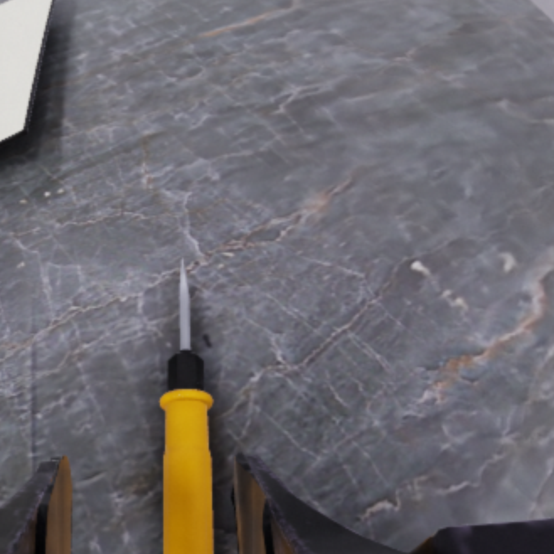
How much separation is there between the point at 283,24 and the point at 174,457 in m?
0.303

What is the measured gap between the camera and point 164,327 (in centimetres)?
22.5

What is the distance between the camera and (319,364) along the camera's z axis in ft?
0.716

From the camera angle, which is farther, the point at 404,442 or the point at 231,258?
the point at 231,258

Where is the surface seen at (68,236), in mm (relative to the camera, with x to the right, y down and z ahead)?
(-98, -21, 252)

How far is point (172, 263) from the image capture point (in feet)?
0.799

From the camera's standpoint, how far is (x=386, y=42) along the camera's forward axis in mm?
353

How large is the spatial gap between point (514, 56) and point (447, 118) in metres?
0.110

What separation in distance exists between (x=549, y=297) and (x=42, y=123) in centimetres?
28.7

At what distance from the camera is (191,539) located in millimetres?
162

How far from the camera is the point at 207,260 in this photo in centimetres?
24.5

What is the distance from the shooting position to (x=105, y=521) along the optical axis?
17.9 cm

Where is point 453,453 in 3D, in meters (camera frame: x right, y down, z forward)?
(0.070, 0.065, 0.199)

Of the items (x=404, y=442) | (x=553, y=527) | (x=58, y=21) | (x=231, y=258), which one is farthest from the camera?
(x=58, y=21)

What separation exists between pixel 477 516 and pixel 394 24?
1.060 ft

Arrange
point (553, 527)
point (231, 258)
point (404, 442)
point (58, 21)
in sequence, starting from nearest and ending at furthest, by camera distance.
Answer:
point (553, 527)
point (404, 442)
point (231, 258)
point (58, 21)

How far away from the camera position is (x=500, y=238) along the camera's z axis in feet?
0.855

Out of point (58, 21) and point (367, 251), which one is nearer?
point (367, 251)

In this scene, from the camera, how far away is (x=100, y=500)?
183 millimetres

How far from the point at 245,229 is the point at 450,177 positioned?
0.113 meters

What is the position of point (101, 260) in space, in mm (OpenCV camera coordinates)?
(-79, -9, 244)

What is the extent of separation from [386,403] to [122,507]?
10.8 cm

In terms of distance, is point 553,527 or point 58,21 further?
point 58,21
